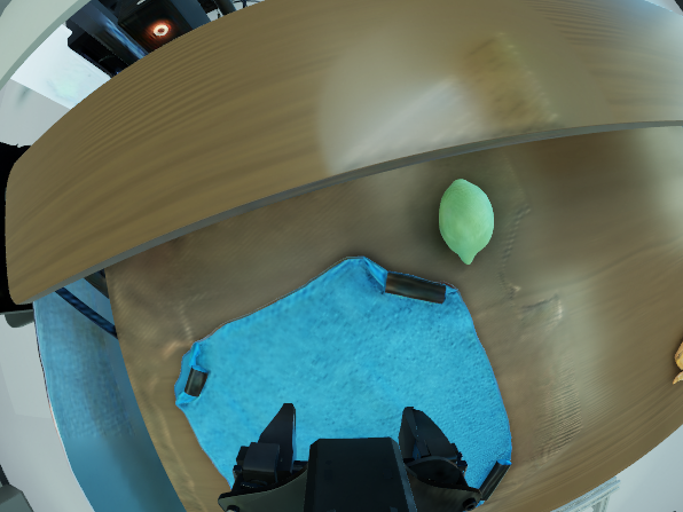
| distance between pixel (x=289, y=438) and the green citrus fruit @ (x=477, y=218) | 18.2 centimeters |
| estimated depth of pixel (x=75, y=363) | 28.4 centimeters |
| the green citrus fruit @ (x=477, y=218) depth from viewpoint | 20.5 centimeters |
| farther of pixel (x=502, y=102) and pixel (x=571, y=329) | pixel (x=571, y=329) |
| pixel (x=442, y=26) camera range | 13.2 centimeters |
